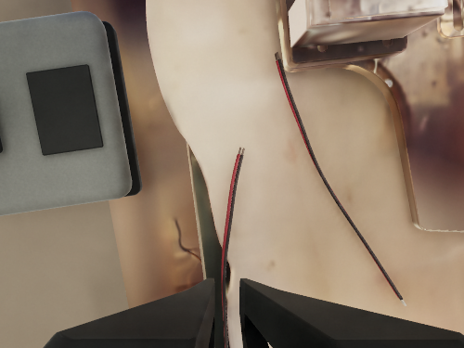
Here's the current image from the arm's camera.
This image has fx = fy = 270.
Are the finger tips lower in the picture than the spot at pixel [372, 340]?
No.
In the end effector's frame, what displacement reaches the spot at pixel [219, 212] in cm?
Left by 0.2 centimetres; up by 2.6 centimetres; forward by 2.9 centimetres.
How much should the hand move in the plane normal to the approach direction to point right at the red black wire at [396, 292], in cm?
Right by 8.8 centimetres; down by 1.6 centimetres.
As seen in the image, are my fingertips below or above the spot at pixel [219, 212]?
Below.
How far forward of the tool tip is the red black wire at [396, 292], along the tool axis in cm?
Roughly 2.9 centimetres.
